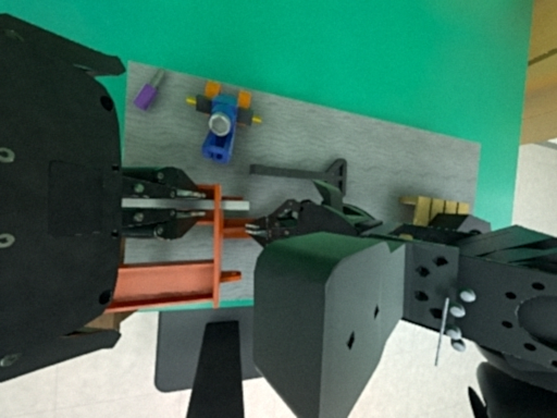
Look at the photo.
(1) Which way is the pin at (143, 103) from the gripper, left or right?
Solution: left
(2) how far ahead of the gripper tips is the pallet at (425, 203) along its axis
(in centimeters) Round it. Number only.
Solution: 18
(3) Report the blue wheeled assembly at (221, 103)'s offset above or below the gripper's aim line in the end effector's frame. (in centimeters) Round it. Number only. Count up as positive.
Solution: 11
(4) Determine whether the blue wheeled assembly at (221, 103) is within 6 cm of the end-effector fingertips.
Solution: no
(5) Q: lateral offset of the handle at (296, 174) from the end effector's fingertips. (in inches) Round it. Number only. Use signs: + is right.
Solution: 4
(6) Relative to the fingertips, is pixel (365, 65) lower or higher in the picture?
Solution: higher
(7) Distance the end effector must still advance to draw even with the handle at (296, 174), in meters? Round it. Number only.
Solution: 0.11
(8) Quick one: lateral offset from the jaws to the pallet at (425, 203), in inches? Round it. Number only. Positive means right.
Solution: 12
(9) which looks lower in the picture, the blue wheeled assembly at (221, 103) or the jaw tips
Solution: the jaw tips
